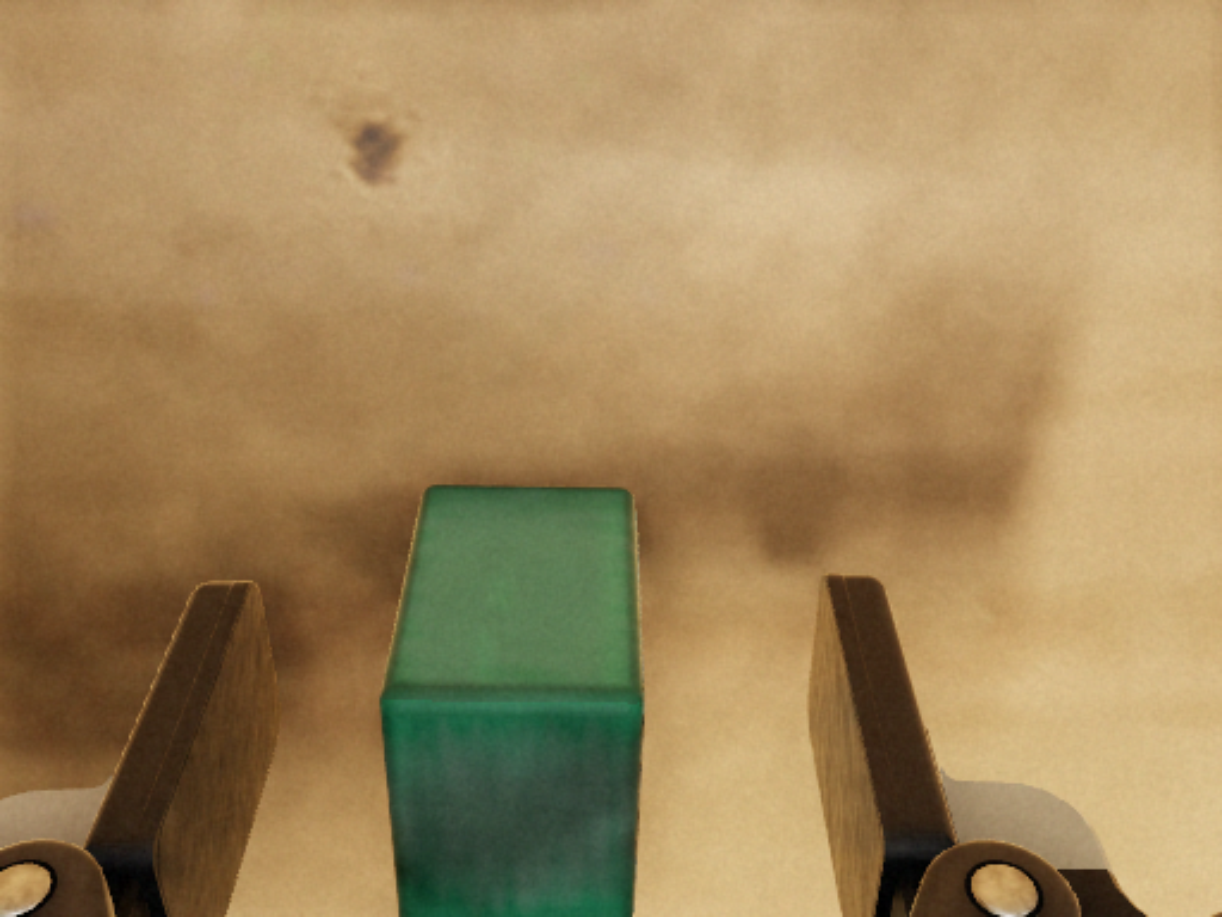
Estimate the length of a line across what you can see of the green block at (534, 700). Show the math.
True span ≈ 2.5 cm
Opposite edges: (380, 700), (644, 700)
Apparent span = 644 - 380 = 264 px
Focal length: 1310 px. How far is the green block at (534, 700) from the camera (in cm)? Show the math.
Depth = focal length * true span / apparent span = 1310 * 2.5 / 264 = 12.4 cm
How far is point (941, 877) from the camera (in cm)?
10.0
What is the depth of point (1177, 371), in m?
0.151
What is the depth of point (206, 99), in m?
0.134
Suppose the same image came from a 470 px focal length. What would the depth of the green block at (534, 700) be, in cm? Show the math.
Depth = focal length * true span / apparent span = 470 * 2.5 / 264 = 4.5 cm
